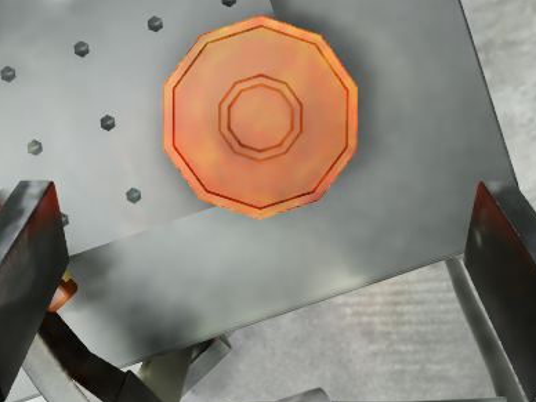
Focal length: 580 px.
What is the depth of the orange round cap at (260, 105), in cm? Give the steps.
Real size ≈ 6.4 cm
Opposite edges: (260, 15), (260, 218)
Size in the image = 218 - 15 = 203 px
Depth = focal length × real size / size in the image = 580 × 6.4 / 203 = 18.3 cm
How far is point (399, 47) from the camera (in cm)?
20.3
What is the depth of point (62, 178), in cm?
19.2
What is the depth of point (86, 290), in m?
0.207
